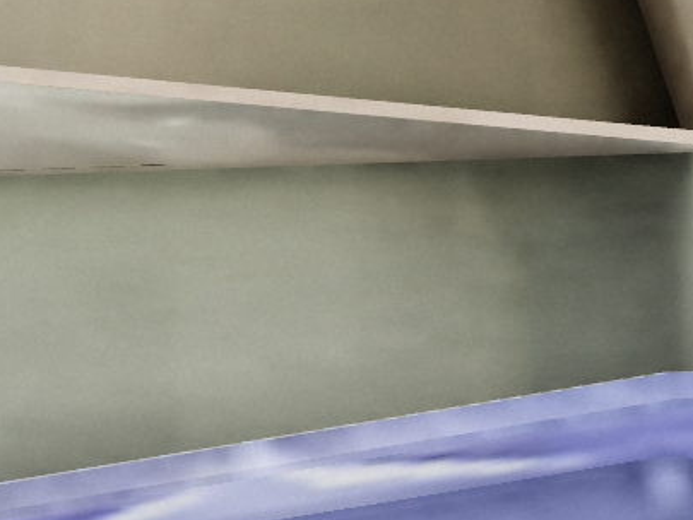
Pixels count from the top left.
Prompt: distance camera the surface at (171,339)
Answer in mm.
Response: Depth: 290 mm.

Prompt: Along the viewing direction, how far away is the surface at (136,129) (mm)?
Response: The depth is 255 mm.

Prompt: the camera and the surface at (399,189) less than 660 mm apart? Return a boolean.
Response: true

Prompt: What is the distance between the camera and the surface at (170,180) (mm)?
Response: Around 292 mm.

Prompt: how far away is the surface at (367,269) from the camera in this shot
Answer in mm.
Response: Approximately 291 mm.

